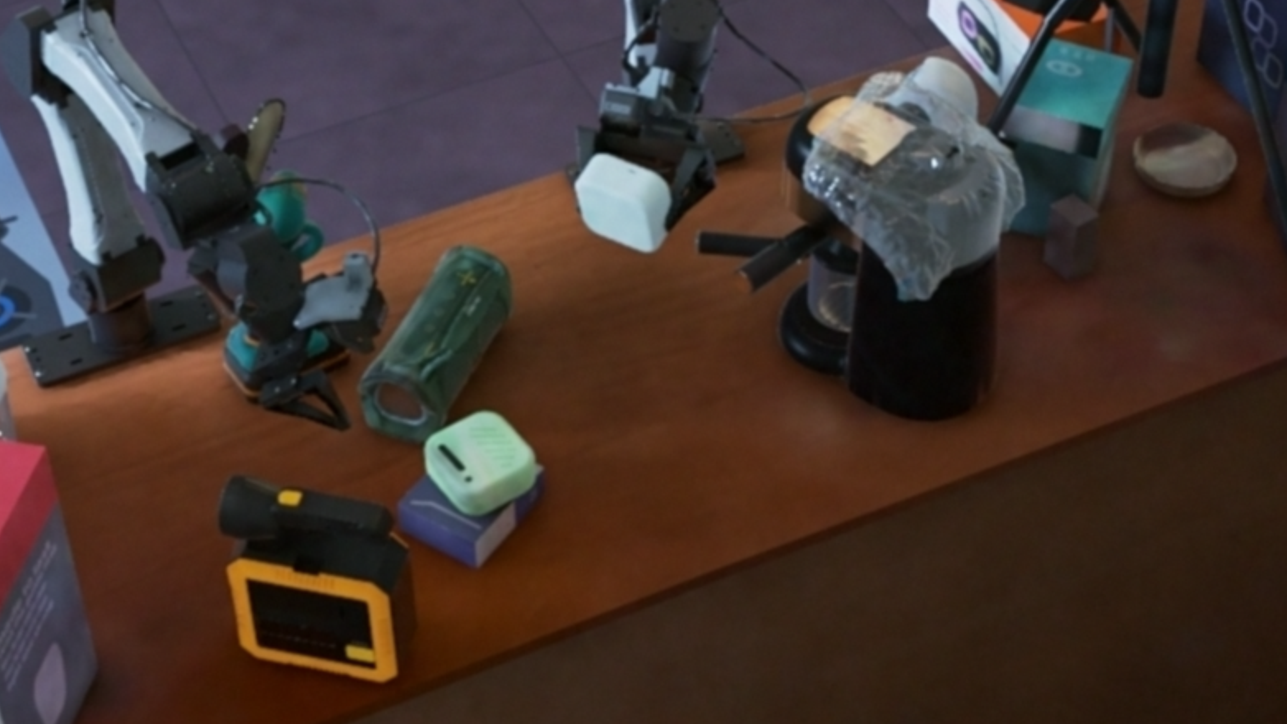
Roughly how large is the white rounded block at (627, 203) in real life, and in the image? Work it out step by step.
True size ~ 9.2 cm
Endpoints: (576, 183), (664, 218)
Size in pixels = sqrt((664 - 576)**2 + (218 - 183)**2) = 95 px
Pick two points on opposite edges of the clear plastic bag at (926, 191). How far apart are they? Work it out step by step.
True size ~ 19.2 cm
Endpoints: (852, 104), (981, 256)
Size in pixels = sqrt((981 - 852)**2 + (256 - 104)**2) = 199 px
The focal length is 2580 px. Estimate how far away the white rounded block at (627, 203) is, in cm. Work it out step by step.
Depth = focal length * true size / size in pixels = 2580 * 9.2 / 95 = 249.9 cm
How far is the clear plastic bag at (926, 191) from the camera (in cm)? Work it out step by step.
Depth = focal length * true size / size in pixels = 2580 * 19.2 / 199 = 248.9 cm
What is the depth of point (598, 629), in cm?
244.9
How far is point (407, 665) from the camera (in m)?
2.37
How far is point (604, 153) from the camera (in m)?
2.56
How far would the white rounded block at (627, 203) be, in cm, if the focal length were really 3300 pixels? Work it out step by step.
Depth = focal length * true size / size in pixels = 3300 * 9.2 / 95 = 319.6 cm
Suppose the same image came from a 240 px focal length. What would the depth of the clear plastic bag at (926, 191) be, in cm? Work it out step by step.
Depth = focal length * true size / size in pixels = 240 * 19.2 / 199 = 23.2 cm
